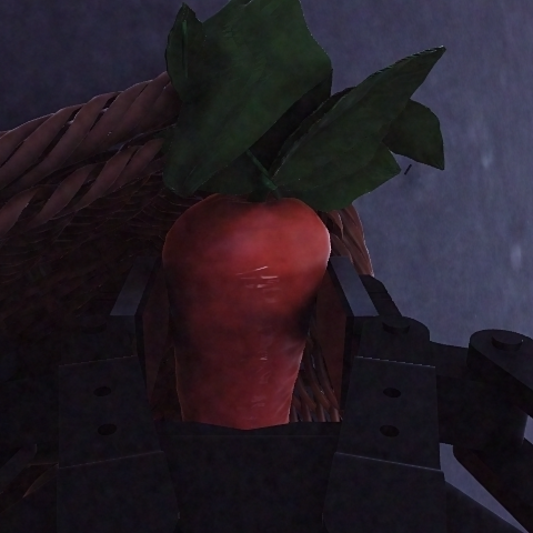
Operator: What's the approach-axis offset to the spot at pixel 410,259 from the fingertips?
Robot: About 13.9 centimeters
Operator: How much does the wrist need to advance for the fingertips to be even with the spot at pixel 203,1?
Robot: About 10.1 centimeters
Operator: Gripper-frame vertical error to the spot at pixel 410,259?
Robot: 4.2 centimeters down
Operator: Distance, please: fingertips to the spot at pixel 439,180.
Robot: About 20.7 centimeters
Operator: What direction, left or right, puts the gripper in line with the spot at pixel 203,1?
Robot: Left
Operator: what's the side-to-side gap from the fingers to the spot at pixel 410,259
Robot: 8.3 centimeters right
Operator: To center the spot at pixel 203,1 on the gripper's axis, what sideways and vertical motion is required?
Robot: 1.4 centimeters left, 7.2 centimeters up
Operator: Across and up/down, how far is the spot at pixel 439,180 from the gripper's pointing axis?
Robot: 10.5 centimeters right, 1.3 centimeters down
